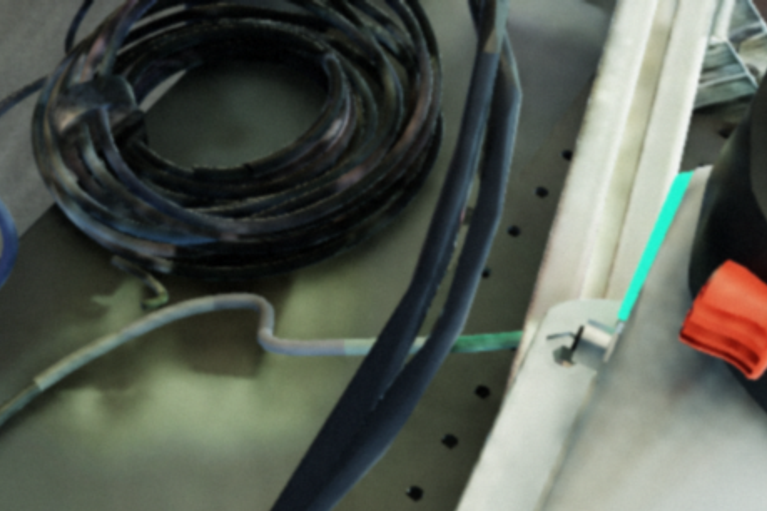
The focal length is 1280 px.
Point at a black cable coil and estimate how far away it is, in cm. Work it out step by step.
Location: (101, 119)
Endpoints: (32, 140), (442, 140)
Apparent span = 442 - 32 = 410 px
True span ≈ 16.7 cm
Depth = focal length × true span / apparent span = 1280 × 16.7 / 410 = 52.1 cm
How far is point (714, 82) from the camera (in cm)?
53.9
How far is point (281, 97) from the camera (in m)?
0.567
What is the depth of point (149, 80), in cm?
55.3
